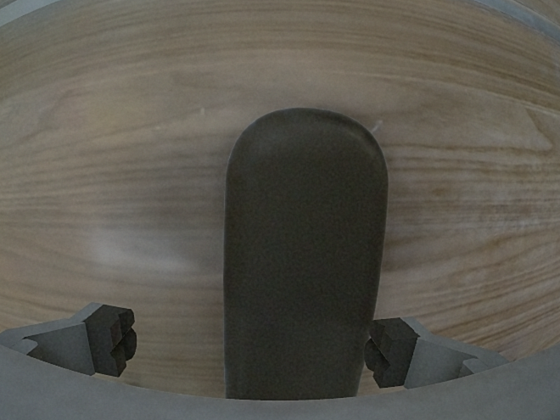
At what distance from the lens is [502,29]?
13.5 centimetres

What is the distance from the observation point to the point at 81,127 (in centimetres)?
12.3

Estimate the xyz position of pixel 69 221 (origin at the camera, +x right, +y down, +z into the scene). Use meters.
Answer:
(-0.111, 0.006, 0.127)

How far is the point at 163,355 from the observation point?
0.139 metres

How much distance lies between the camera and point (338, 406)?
36 mm

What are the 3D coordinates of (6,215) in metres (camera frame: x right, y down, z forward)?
(-0.164, 0.003, 0.122)

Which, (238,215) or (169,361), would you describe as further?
(169,361)

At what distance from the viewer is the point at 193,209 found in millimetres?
132

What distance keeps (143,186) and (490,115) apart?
0.647ft

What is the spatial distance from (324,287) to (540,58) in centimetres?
23.3

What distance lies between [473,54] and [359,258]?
0.478 ft

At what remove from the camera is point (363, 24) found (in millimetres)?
129

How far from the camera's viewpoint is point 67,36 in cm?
11.5

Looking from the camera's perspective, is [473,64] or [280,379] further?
[473,64]

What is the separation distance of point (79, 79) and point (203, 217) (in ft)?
0.335

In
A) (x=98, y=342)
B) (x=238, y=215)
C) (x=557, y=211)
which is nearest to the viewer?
(x=98, y=342)

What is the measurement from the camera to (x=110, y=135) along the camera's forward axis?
0.125m
